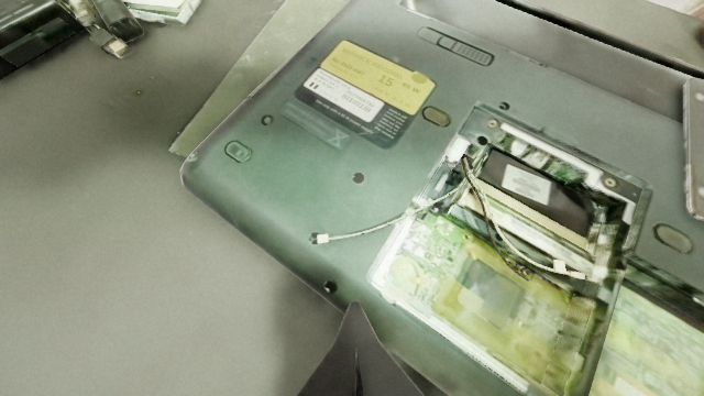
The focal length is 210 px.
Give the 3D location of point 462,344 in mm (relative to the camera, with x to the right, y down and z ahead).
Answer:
(49, 65, 93)

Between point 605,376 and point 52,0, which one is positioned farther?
point 52,0

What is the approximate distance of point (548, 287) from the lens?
0.108 meters

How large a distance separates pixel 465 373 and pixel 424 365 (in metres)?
0.017

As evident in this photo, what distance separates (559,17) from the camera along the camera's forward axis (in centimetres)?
14.6

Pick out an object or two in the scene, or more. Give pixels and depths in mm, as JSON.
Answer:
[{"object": "thin cream antenna wire", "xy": [561, 270], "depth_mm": 98}]

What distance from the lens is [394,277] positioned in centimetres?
10.8

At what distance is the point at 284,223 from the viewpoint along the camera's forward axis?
108mm

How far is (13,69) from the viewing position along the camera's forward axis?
0.607 ft

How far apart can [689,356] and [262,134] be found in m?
0.242

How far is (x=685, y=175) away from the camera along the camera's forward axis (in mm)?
108

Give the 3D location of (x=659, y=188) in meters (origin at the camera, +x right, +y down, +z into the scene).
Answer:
(0.158, -0.005, 0.107)

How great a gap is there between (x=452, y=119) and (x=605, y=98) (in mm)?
93

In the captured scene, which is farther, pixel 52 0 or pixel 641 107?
pixel 52 0

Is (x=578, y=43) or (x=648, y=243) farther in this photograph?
(x=578, y=43)

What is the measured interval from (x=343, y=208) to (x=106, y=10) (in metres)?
0.292

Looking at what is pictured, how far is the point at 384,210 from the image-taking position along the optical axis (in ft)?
0.356

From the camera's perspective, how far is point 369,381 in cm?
5.0
